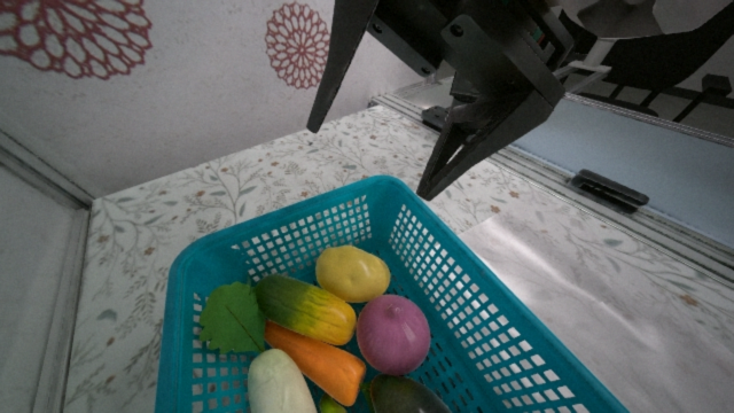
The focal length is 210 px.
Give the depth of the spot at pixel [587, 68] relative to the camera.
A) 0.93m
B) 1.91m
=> A
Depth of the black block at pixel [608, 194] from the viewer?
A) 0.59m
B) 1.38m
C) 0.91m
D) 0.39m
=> D
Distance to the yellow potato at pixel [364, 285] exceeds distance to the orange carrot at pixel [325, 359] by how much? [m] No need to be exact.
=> 0.04m.
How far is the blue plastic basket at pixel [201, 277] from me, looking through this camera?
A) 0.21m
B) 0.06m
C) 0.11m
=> A
